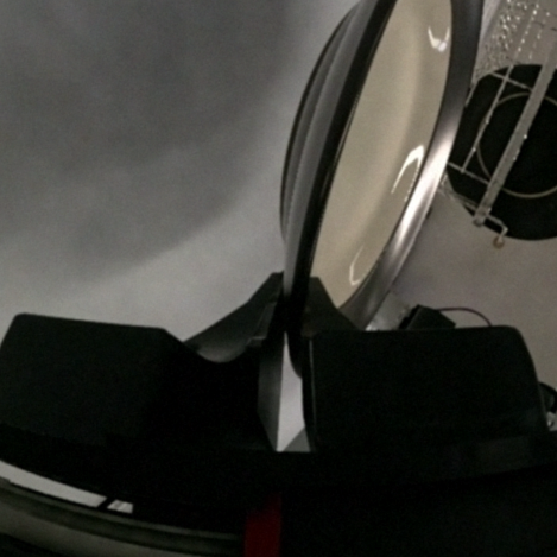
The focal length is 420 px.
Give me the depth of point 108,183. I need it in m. It's 0.206 meters away.
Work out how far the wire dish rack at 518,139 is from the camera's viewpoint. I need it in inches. Looks like 15.3 inches.
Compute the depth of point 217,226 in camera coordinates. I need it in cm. About 31.2 centimeters.
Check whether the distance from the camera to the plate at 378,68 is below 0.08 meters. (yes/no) no
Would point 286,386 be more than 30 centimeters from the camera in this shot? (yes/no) yes
